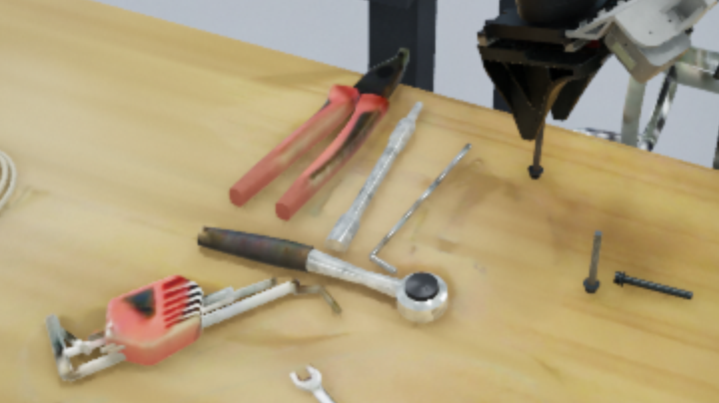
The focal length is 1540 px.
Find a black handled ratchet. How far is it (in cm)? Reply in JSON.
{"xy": [414, 290], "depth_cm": 106.2}
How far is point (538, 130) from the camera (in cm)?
113.2
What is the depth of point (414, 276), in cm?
107.1
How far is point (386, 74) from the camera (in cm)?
127.0
